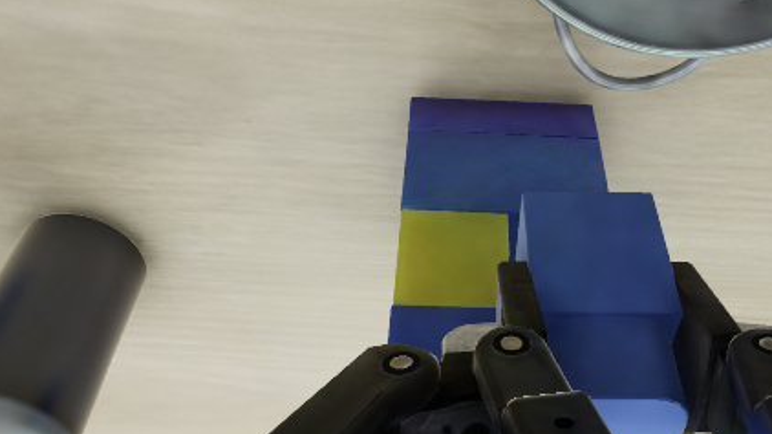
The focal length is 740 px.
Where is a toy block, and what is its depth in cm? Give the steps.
Pixel: (522, 123)
Edges: (410, 112), (596, 122)
Size in the image = √((596 − 410)² + (122 − 112)²) = 186 px
Physical size ≈ 6.2 cm
Depth = focal length × physical size / size in the image = 740 × 6.2 / 186 = 24.7 cm
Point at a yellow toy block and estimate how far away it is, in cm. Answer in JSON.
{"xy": [428, 238], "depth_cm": 20.7}
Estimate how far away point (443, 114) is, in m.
0.246
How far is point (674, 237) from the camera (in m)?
0.301
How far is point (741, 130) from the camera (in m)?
0.263
